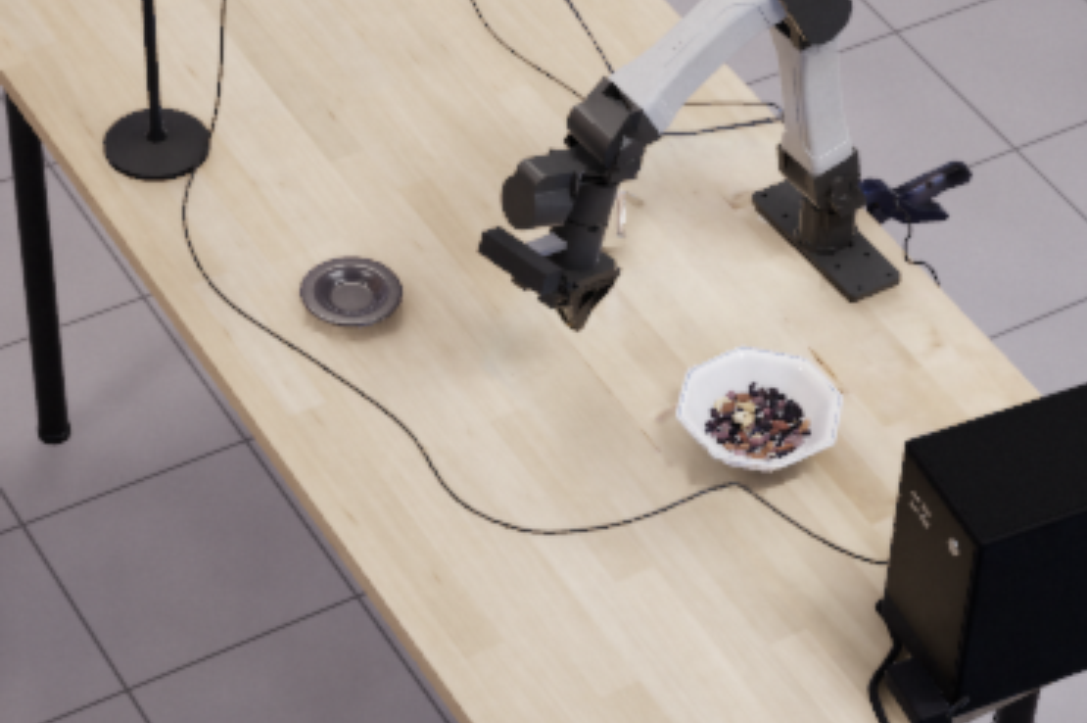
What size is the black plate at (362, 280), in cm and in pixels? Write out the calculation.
Physical size ≈ 11.0 cm
Edges: (299, 290), (402, 290)
Size in pixels = 402 - 299 = 103 px
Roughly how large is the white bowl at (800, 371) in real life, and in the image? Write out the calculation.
Physical size ≈ 16.5 cm
Edges: (681, 394), (836, 425)
Size in pixels = sqrt((836 - 681)^2 + (425 - 394)^2) = 158 px
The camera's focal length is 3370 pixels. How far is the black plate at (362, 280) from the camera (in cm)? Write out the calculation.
Depth = focal length * physical size / size in pixels = 3370 * 11.0 / 103 = 359.9 cm
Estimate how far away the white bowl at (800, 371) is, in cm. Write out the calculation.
Depth = focal length * physical size / size in pixels = 3370 * 16.5 / 158 = 351.9 cm
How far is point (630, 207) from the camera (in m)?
3.79
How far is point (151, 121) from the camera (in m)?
3.78
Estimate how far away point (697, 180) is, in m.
3.83
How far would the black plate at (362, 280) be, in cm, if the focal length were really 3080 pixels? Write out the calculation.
Depth = focal length * physical size / size in pixels = 3080 * 11.0 / 103 = 328.9 cm
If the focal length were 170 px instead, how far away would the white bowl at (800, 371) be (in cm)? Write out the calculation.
Depth = focal length * physical size / size in pixels = 170 * 16.5 / 158 = 17.8 cm
